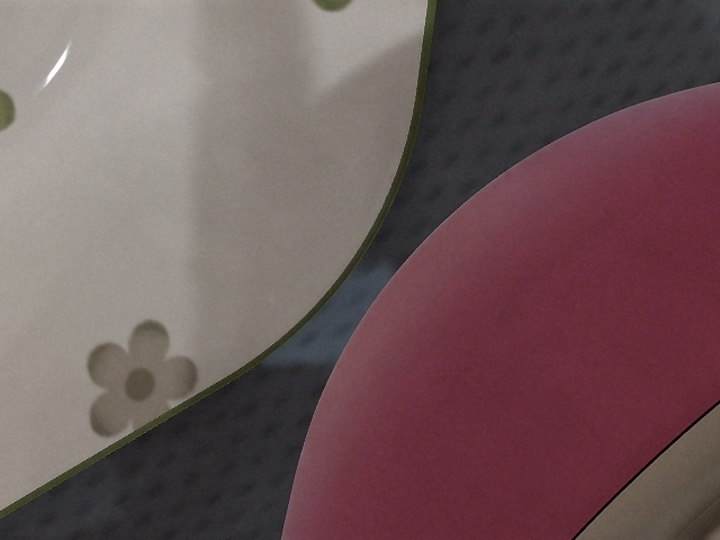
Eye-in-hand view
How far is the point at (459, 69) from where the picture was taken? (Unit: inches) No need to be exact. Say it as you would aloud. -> seven inches
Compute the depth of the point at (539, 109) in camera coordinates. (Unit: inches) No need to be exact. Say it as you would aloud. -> seven inches
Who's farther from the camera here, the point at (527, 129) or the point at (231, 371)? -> the point at (527, 129)
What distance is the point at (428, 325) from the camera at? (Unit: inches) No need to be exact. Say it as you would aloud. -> three inches
